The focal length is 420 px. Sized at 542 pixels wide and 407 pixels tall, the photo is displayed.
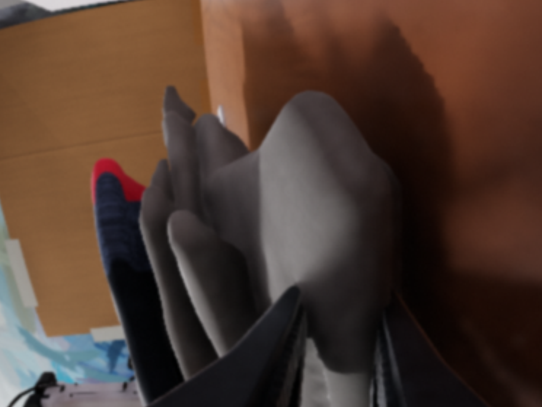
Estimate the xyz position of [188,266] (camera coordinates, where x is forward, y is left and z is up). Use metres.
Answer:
(0.105, 0.021, -0.016)

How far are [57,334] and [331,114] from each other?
1.26m

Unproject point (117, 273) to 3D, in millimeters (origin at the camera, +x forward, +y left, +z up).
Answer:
(169, 65, -30)

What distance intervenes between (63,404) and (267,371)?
0.57 m

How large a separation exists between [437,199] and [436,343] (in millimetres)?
35

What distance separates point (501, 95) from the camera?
0.05 meters

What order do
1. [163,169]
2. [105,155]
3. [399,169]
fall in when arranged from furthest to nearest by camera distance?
[105,155] → [163,169] → [399,169]

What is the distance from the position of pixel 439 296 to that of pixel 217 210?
0.289ft

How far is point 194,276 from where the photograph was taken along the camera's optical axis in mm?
106

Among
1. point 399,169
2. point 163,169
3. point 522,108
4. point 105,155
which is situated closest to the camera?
point 522,108

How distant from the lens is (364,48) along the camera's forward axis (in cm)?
9.3

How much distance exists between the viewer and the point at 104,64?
0.90 metres

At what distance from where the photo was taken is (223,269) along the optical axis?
11.3cm

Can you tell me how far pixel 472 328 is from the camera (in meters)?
0.07

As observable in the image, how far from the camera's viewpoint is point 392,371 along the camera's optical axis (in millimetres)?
64

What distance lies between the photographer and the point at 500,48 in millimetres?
49

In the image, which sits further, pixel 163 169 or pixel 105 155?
pixel 105 155

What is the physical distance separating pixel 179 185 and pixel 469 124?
12.2 cm

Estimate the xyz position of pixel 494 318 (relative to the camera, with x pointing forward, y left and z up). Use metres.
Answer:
(0.063, -0.037, -0.021)

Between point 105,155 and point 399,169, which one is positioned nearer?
point 399,169

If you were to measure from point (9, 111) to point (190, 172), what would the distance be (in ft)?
3.19

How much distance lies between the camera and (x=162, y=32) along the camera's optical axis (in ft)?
2.94

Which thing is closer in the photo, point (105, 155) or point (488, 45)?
point (488, 45)
